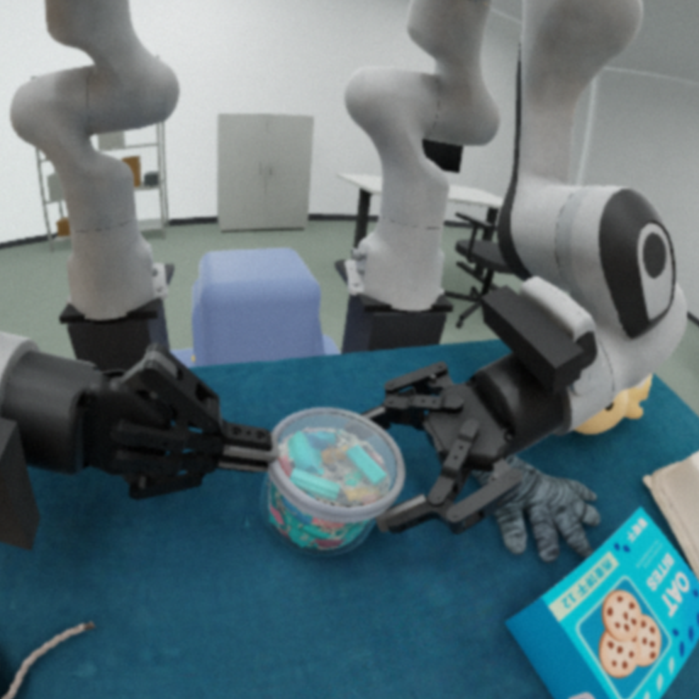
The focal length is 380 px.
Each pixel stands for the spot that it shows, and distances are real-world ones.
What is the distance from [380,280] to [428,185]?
176 millimetres

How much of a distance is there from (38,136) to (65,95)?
2.71 inches

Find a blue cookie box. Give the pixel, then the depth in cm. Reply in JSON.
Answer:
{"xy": [633, 598], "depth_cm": 19.4}

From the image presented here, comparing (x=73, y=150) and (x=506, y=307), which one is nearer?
(x=506, y=307)

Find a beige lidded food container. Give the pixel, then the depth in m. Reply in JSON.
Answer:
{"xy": [686, 496], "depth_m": 0.303}

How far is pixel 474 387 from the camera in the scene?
30.1cm

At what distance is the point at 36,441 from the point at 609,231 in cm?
38.0

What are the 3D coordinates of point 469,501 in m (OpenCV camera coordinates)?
(0.082, 0.099, 0.232)

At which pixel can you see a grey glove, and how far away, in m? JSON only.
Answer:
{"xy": [536, 491], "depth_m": 0.336}

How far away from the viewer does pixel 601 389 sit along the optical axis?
250 millimetres

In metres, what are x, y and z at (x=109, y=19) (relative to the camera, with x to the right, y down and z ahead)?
(-0.258, -0.397, 0.261)

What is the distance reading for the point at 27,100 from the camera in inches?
11.30

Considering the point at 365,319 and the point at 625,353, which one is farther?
the point at 365,319

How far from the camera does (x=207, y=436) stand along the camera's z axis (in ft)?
0.70

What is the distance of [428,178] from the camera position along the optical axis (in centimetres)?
52.9

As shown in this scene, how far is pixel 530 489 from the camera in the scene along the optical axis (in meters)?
0.34

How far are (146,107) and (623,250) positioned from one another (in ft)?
1.79

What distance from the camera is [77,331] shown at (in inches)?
19.17

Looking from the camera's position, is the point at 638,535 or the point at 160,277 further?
the point at 160,277

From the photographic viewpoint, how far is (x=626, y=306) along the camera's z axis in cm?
22.9
